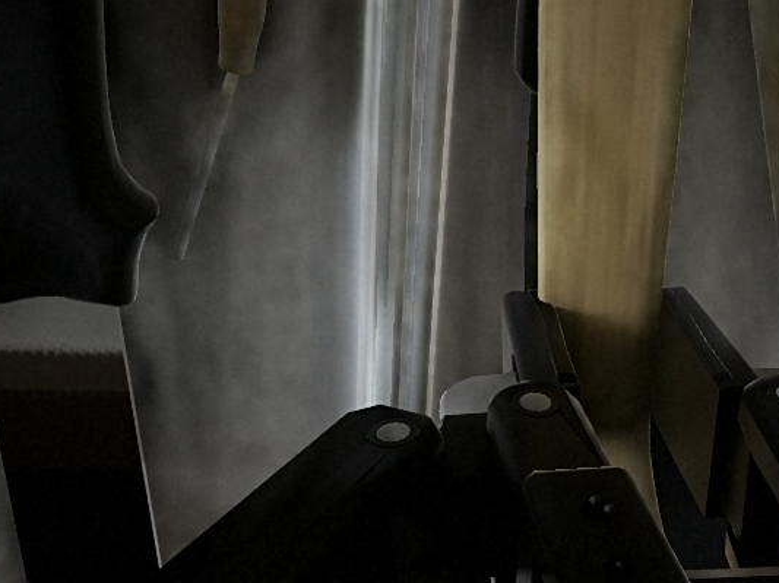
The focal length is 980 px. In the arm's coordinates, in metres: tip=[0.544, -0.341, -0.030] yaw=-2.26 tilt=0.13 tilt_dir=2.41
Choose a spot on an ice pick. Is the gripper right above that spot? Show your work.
Ice pick: pixel (234, 60)
Going straight down, the gripper lands at: (557, 236)
Offset right in the image ≈ -0.063 m
Offset up in the image ≈ 0.040 m
Image right, in the arm's axes = (cos(yaw), sin(yaw)) = (cos(-2.26), sin(-2.26)) = (-0.636, -0.772)
Image up, in the arm's axes = (-sin(yaw), cos(yaw)) = (0.772, -0.636)
Move = offset right × image right + offset up × image up = -0.063 × (-0.636, -0.772) + 0.040 × (0.772, -0.636) = (0.071, 0.023) m
Target = tip + move = (0.544, -0.341) + (0.071, 0.023) = (0.615, -0.318) m
Distance to move = √(0.071² + 0.023²) = 0.075 m
Lined up (within 0.02 m)? 0.075 ≥ 0.02, so no
